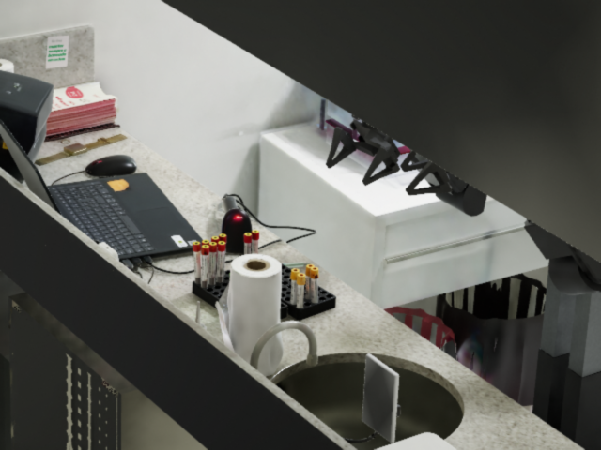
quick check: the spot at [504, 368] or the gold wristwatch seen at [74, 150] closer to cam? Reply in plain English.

It's the gold wristwatch seen at [74, 150].

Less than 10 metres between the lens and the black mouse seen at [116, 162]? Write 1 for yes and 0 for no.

1

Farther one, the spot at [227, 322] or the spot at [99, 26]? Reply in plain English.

Looks like the spot at [99, 26].

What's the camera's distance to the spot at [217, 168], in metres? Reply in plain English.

I'd estimate 5.25 metres.

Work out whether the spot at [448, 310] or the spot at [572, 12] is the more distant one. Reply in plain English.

The spot at [448, 310], I'd say.

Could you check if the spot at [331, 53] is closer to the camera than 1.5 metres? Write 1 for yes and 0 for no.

0

